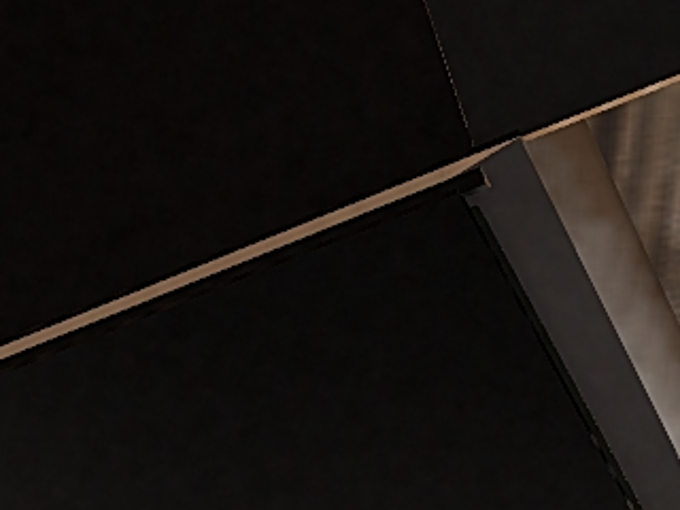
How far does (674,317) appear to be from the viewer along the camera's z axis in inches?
5.99

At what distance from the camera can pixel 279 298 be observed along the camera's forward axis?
0.093 meters

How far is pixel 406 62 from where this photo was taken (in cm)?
9.0

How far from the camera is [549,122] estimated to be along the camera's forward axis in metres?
0.084

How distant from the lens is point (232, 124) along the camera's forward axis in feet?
0.312

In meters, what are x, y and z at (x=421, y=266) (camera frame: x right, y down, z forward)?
(0.007, 0.001, 0.090)

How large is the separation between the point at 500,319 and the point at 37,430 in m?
0.043

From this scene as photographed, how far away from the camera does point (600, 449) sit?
3.99 inches

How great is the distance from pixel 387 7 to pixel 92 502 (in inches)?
2.13

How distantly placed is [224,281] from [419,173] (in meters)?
0.019

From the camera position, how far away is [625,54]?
8.3cm

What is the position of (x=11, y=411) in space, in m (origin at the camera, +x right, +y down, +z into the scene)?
(-0.029, 0.014, 0.103)

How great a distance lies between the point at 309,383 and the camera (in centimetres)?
9.8

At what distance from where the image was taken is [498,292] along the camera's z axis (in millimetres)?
91

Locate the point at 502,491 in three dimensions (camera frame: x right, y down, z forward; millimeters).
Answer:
(15, 22, 104)

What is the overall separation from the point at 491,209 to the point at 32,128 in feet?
0.141
